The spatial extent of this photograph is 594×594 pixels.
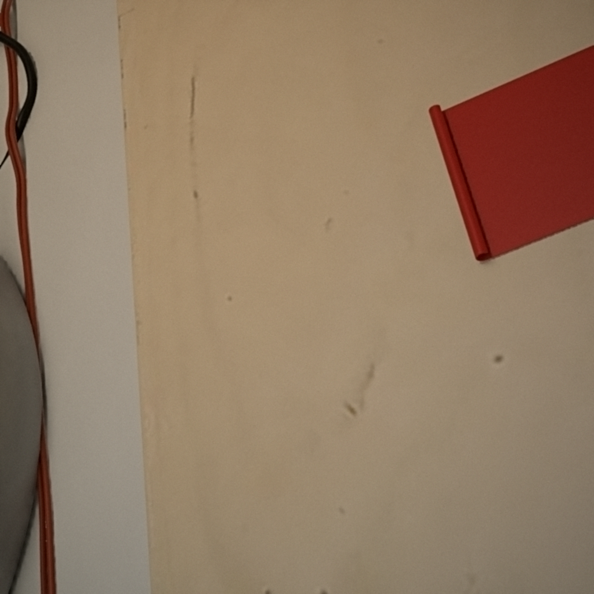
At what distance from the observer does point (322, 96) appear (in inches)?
13.26

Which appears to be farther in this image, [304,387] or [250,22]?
[250,22]

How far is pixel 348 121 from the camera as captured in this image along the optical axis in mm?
327

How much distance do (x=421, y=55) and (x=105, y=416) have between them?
134 millimetres

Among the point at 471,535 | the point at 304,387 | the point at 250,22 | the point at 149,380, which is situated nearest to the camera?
the point at 471,535

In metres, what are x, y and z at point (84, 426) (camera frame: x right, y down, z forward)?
(-0.061, 0.037, 0.340)

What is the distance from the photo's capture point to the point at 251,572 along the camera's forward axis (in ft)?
0.908

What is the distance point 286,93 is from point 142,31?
0.073 metres

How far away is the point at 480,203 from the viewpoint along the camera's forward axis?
0.958ft

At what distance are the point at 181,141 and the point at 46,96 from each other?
0.088 metres

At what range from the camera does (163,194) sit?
351 millimetres

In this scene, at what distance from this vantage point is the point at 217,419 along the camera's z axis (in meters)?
0.302

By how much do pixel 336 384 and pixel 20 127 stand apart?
0.185 m

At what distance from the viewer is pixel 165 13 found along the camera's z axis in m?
0.390

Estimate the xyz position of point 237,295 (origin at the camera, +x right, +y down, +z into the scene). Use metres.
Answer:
(-0.016, 0.000, 0.318)

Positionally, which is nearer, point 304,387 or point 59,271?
point 304,387

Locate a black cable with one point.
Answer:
(31, 97)

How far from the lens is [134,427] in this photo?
0.331 m
